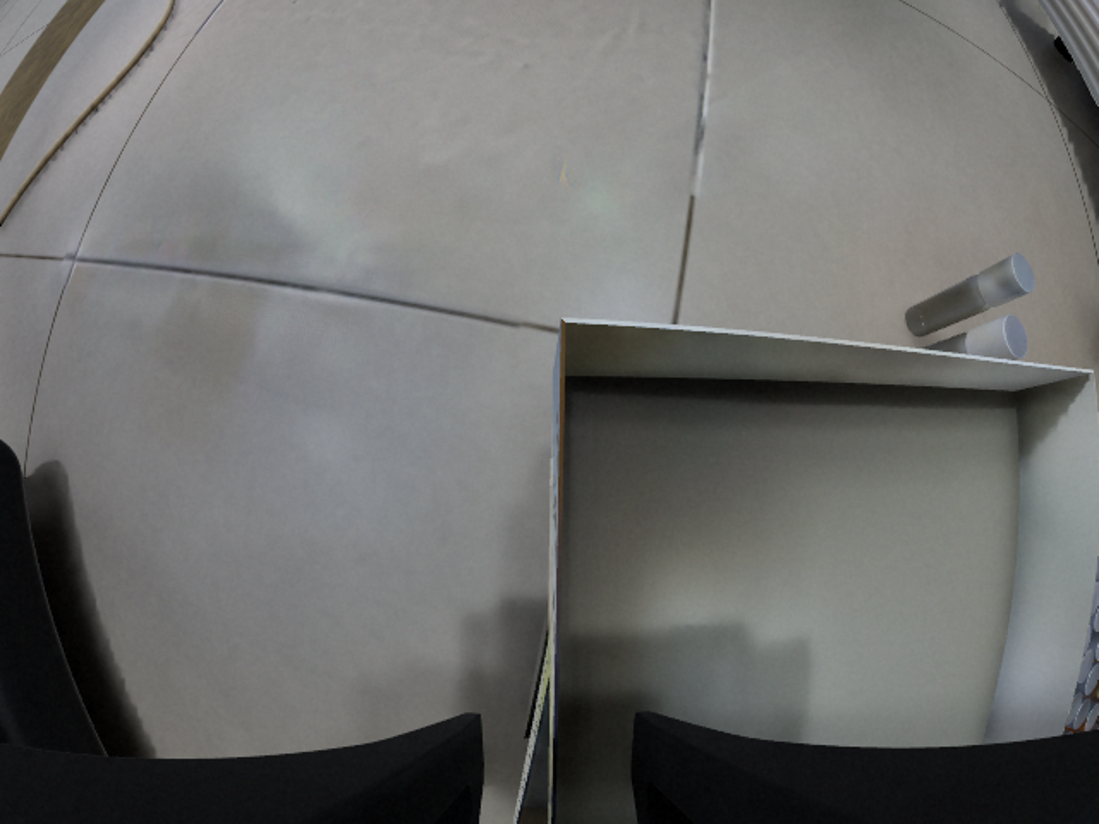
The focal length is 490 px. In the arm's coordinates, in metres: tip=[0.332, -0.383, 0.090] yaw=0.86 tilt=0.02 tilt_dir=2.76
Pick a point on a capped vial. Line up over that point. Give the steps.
Capped vial: at (1000, 278)
Going straight down, the gripper lands at: (556, 689)
Error right in the picture ≈ 0.188 m
Error up in the picture ≈ 0.121 m
Picture right, in the arm's axes = (cos(yaw), sin(yaw)) = (cos(0.86), sin(0.86)) = (0.652, 0.758)
Picture up, in the arm's axes = (-sin(yaw), cos(yaw)) = (-0.758, 0.652)
Move = error right × picture right + error up × picture up = 0.188 × (0.652, 0.758) + 0.121 × (-0.758, 0.652) = (0.031, 0.221) m
Goal = tip + move = (0.332, -0.383) + (0.031, 0.221) = (0.363, -0.162) m
Distance to move = √(0.031² + 0.221²) = 0.223 m
Lined up before moving (within 0.02 m)? 0.223 ≥ 0.02, so no
